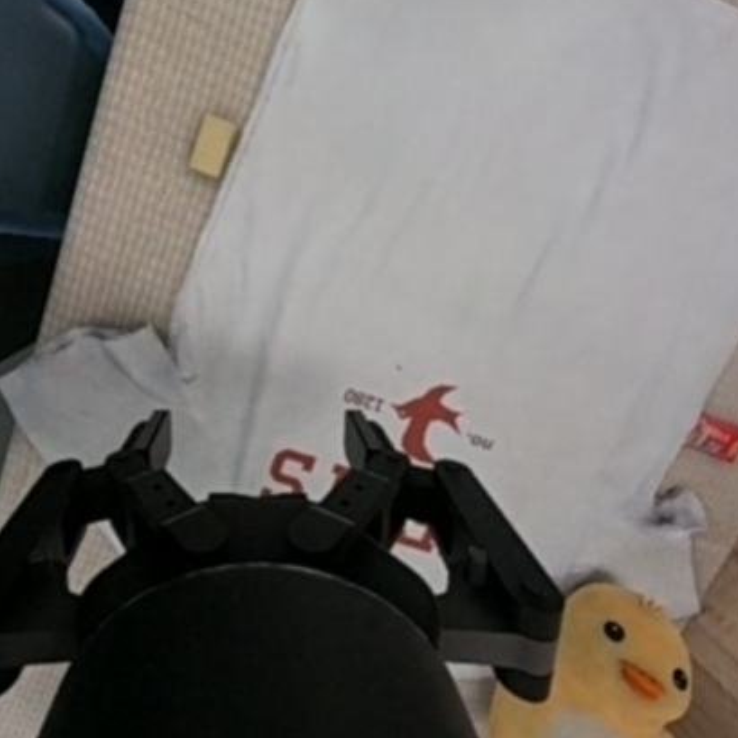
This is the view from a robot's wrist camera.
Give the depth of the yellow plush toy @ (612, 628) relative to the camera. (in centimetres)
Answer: The estimated depth of the yellow plush toy @ (612, 628) from the camera is 47 cm.
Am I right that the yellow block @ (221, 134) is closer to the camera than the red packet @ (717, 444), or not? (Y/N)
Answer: Y
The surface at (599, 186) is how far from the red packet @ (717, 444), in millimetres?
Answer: The surface at (599, 186) lies at a distance from the red packet @ (717, 444) of about 277 mm.
